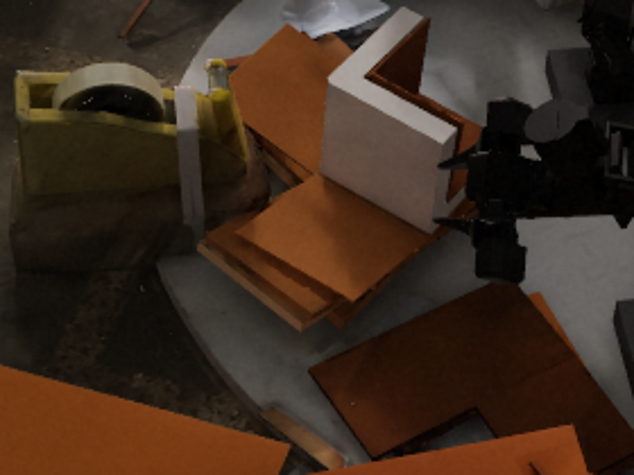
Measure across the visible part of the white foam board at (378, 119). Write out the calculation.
Real size ≈ 20.4 cm
Edge pixels: (357, 48), (410, 223)
Apparent size = sqrt((410 - 357)^2 + (223 - 48)^2) = 183 px
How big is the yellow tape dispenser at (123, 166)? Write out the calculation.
Real size ≈ 26.8 cm
Edge pixels: (13, 171), (262, 161)
Apparent size = sqrt((262 - 13)^2 + (171 - 161)^2) = 249 px
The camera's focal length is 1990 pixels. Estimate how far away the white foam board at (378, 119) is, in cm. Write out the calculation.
Distance from the camera = focal length * real size / apparent size = 1990 * 20.4 / 183 = 221.8 cm
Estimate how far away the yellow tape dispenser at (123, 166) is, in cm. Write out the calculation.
Distance from the camera = focal length * real size / apparent size = 1990 * 26.8 / 249 = 214.2 cm
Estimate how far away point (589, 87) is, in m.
2.387
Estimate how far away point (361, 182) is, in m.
2.222
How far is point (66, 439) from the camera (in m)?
1.824
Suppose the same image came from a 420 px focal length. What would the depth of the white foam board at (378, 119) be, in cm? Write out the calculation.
Distance from the camera = focal length * real size / apparent size = 420 * 20.4 / 183 = 46.8 cm
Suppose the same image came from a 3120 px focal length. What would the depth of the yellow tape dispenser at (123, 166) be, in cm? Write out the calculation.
Distance from the camera = focal length * real size / apparent size = 3120 * 26.8 / 249 = 335.8 cm
